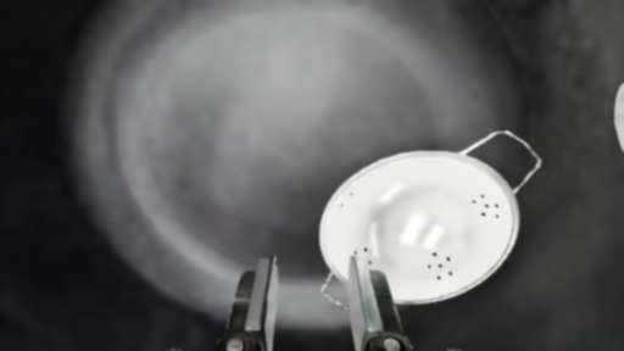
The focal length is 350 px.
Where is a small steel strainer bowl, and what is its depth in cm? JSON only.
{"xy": [406, 233], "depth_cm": 21.6}
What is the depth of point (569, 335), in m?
0.143
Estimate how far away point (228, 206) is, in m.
0.219
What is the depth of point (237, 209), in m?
0.219
